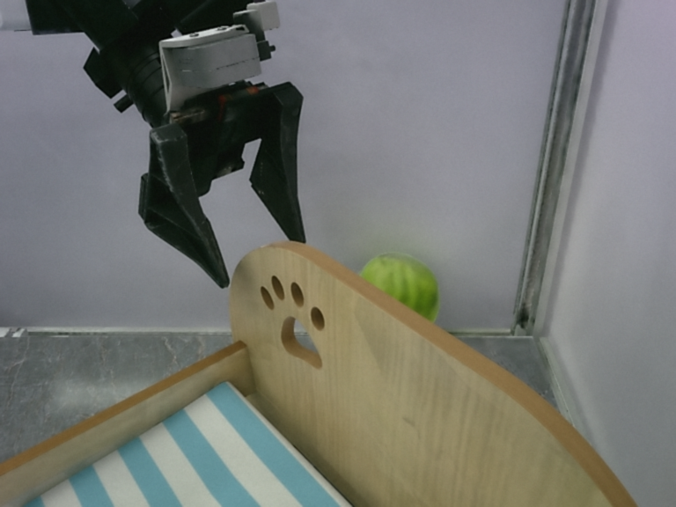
Prompt: Could you check if the spot at pixel <2, 469> is closer to the camera than 30 centimetres? Write 1 for yes and 0 for no.
Response: 0

Prompt: Which is closer to the camera if you compare the spot at pixel <196, 428> and the spot at pixel <554, 413>?
Response: The nearer one is the spot at pixel <554, 413>.

Prompt: For this image, determine the depth of the spot at pixel <488, 410>. A rough figure will do.
Response: I'd estimate 31 centimetres.

Prompt: Which of the spot at pixel <93, 20> and the spot at pixel <455, 502> is the camera farther from?
Response: I'd go with the spot at pixel <93, 20>.

Prompt: How far from the camera would you say the spot at pixel <246, 484> is? A rough figure will do.
Response: Its depth is about 45 centimetres.

Prompt: how far apart the spot at pixel <455, 502> and the spot at pixel <488, 410>
A rough figure will do.
Response: ~9 centimetres

Prompt: Checking: how far is the spot at pixel <2, 469> from the spot at pixel <196, 428>? A rough figure will do.
Response: It's about 14 centimetres.

